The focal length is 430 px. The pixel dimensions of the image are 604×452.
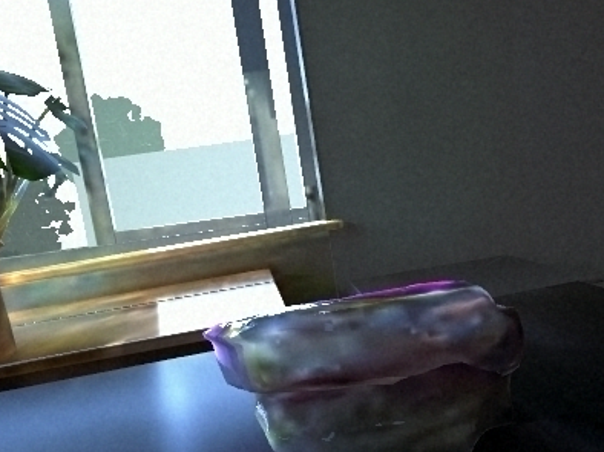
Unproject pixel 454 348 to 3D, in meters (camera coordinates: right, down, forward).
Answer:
(0.098, 0.079, 0.273)

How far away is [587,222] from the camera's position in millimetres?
1250

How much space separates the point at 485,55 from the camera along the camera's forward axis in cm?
117.6

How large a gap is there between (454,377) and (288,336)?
12.1 cm

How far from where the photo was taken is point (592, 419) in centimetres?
30.3

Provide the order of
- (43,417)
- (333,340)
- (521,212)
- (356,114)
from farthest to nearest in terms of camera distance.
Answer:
1. (521,212)
2. (356,114)
3. (43,417)
4. (333,340)

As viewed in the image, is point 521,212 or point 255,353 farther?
point 521,212

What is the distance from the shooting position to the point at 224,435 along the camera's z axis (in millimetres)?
358

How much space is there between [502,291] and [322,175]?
1.712 ft

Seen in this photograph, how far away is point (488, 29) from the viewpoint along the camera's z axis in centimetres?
117.2

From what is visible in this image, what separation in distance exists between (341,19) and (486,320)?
3.386ft

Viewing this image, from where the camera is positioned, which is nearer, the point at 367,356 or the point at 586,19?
the point at 367,356

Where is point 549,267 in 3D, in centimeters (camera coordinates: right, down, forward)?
(58.6, 9.8, 100.3)

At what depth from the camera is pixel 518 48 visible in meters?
1.186

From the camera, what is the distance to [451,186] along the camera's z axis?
119.1 centimetres

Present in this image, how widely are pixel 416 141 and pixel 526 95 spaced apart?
0.345 m

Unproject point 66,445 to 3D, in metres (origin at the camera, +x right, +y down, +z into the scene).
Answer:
(-0.210, 0.196, 0.384)

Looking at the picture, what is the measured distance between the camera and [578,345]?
1.375 ft

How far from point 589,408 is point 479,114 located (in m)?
1.015

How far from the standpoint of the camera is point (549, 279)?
907mm

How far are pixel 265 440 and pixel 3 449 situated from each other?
0.825 feet

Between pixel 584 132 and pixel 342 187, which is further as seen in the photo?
pixel 584 132

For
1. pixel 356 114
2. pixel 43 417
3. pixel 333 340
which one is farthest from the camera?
pixel 356 114
